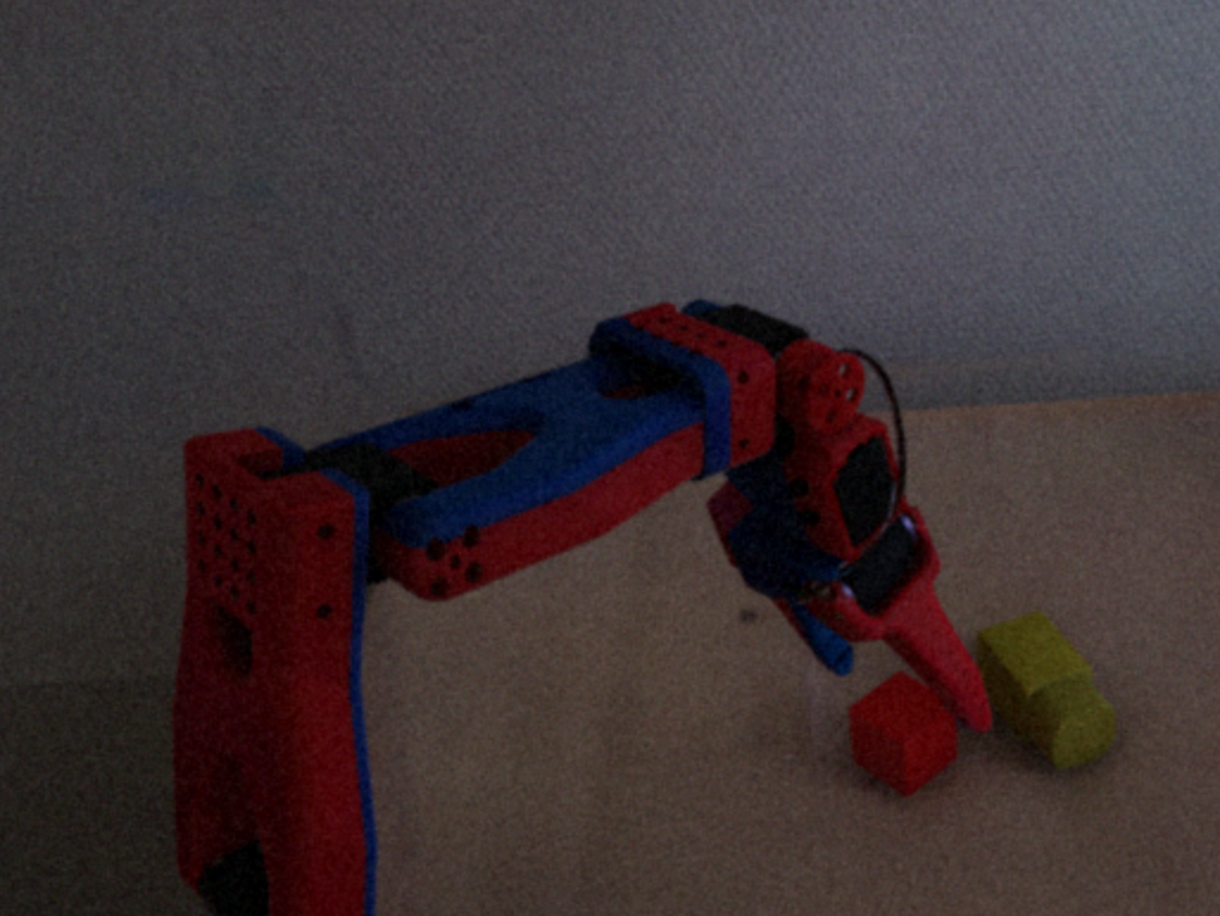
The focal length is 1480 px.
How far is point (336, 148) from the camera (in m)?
0.782
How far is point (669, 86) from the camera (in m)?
0.760
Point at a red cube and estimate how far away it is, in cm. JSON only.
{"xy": [900, 738], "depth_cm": 57.2}
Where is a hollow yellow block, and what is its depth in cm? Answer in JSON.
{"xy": [1049, 691], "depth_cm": 58.5}
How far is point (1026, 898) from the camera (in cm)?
54.4
